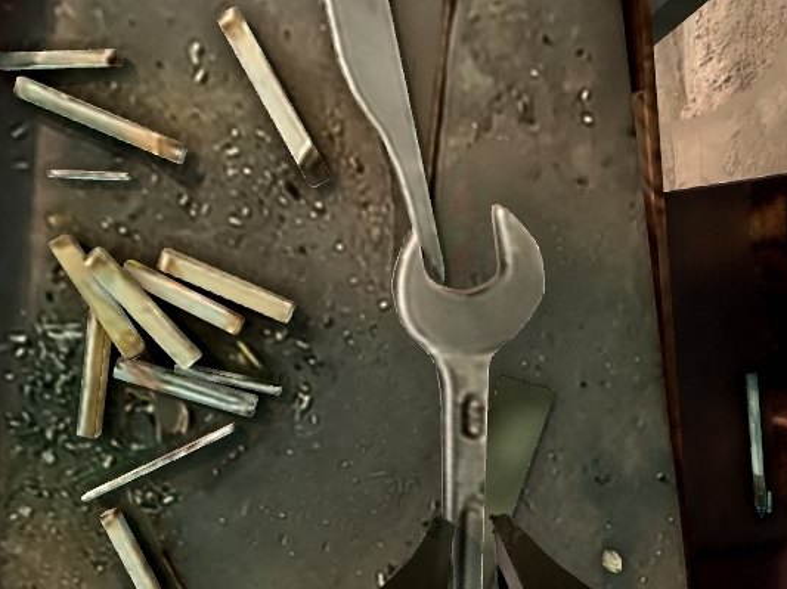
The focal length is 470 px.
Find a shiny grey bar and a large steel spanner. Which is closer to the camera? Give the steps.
Shiny grey bar: at (136, 371), depth ~ 17.8 cm
Large steel spanner: at (439, 312), depth ~ 11.6 cm
Depths: 11.6 < 17.8
Answer: large steel spanner
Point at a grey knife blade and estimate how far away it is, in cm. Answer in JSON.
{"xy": [378, 99], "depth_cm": 16.8}
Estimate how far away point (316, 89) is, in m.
0.170
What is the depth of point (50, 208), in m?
0.173
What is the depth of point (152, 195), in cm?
17.3
